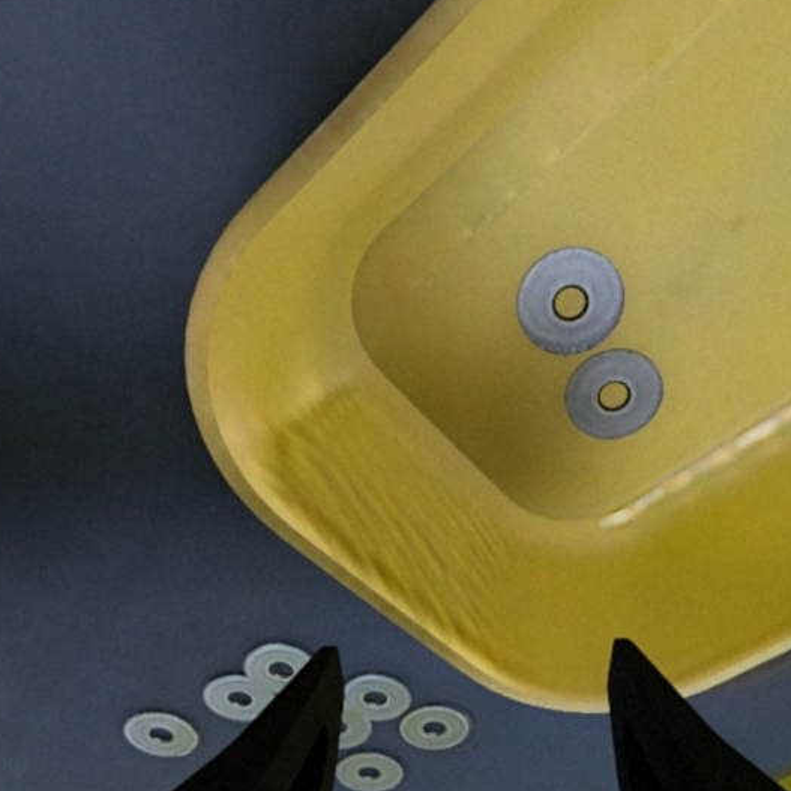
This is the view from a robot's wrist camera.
The washer at 141,725 lies roughly 22.9cm from the fingertips.
